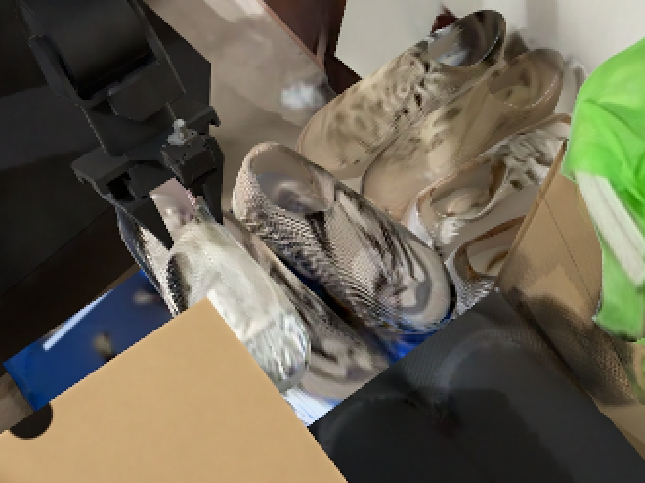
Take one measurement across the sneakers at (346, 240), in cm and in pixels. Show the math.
Actual size ≈ 8.8 cm
Opposite edges: (317, 279), (373, 205)
Size in the image = √((373 - 317)² + (279 - 205)²) = 93 px
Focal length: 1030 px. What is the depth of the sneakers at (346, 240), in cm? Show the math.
Depth = focal length × actual size / size in the image = 1030 × 8.8 / 93 = 97.5 cm
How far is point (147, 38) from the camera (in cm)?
71.1
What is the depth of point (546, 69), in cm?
102.3
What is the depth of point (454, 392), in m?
0.712
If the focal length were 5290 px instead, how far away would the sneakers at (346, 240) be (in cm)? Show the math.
Depth = focal length × actual size / size in the image = 5290 × 8.8 / 93 = 500.6 cm
